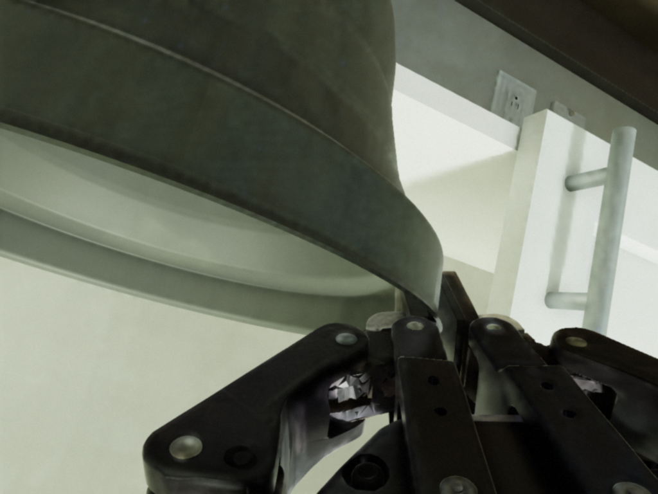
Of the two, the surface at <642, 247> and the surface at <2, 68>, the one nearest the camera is the surface at <2, 68>.
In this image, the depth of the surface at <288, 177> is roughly 3.5 inches.
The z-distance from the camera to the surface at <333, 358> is 4.5 inches.
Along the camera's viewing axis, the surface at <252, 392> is 4.0 inches out.
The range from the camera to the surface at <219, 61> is 3.8 inches.
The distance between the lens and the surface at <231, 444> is 3.4 inches.
